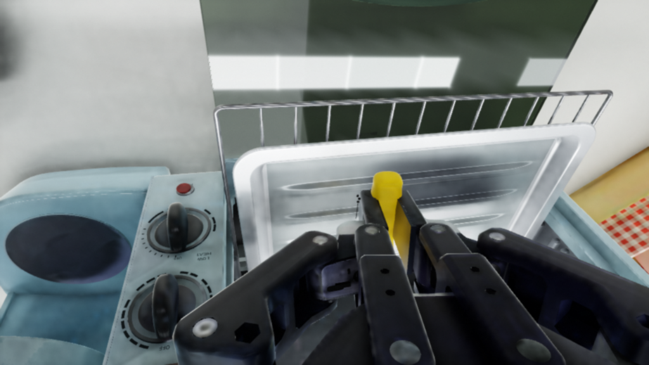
(1) What distance separates the point at <116, 0> from the camera?
Solution: I'd say 22.2cm.
(2) Of the point at <317, 269> and the point at <573, 252>, which lies nearer to the camera?
Solution: Should be the point at <317, 269>.
(3) How far does the camera sit from the point at <54, 226>?
Solution: Looks like 27.1cm.
